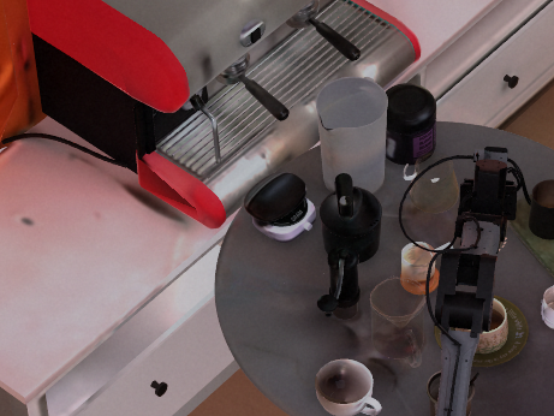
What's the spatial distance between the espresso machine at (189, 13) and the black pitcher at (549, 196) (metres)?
Approximately 0.75m.
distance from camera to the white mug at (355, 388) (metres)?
Approximately 4.35m.
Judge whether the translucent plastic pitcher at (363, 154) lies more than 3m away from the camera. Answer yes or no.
Yes.
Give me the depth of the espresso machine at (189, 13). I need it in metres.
Approximately 4.50m.
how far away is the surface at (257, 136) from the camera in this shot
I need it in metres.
Approximately 4.72m.
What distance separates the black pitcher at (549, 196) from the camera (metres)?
Approximately 4.59m.
